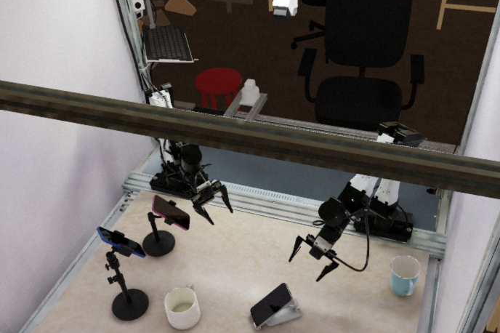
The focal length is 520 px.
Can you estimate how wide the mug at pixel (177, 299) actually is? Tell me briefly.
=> About 0.09 m across.
